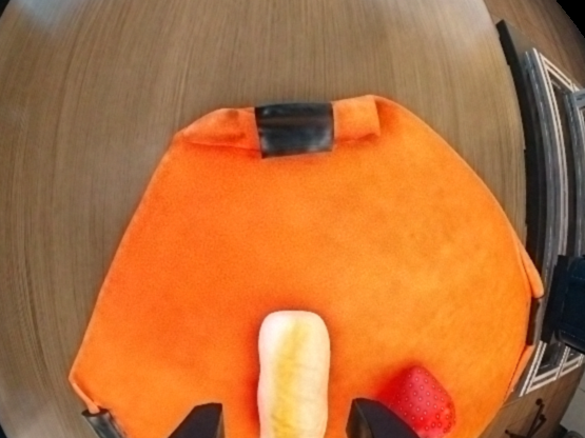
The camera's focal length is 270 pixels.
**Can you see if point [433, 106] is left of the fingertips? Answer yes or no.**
No.

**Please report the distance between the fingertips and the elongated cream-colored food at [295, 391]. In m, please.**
About 0.014 metres.

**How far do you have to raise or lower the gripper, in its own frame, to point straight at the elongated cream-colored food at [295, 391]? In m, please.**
Up by 0.012 metres.

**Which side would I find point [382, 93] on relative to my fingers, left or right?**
Right.

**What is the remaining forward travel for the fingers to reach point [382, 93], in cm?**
About 2.9 centimetres.

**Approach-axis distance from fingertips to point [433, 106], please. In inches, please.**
About 1.1 inches.

